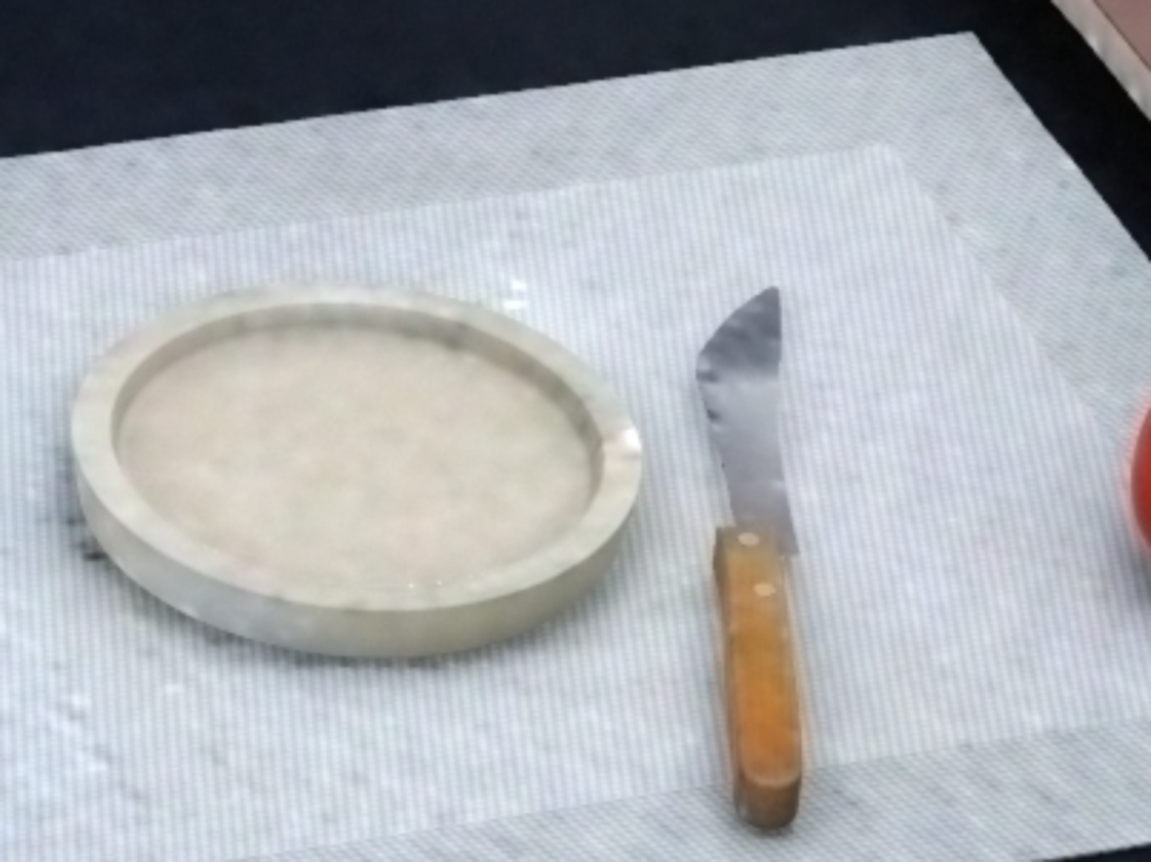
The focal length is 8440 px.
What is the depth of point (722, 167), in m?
2.028
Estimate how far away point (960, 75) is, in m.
2.069
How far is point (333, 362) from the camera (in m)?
1.931
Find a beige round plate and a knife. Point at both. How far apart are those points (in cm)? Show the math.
Beige round plate: pixel (453, 428), depth ≈ 191.1 cm
Knife: pixel (768, 723), depth ≈ 181.6 cm
Gap across the image ≈ 8.8 cm
Depth gap = 191.1 - 181.6 = 9.5 cm
Straight-line distance = sqrt(gap across the image^2 + depth gap^2) = sqrt(8.8^2 + 9.5^2) = 12.9 cm
